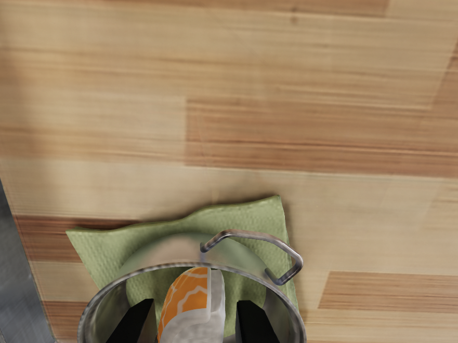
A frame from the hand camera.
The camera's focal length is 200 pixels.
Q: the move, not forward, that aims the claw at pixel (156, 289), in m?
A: Left: 0.022 meters, up: 0.007 meters
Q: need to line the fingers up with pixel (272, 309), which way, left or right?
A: Right
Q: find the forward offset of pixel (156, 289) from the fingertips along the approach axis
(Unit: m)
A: 0.010 meters
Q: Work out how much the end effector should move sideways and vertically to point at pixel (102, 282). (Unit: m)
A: Left: 0.051 meters, up: 0.012 meters
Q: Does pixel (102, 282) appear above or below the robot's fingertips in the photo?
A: Above
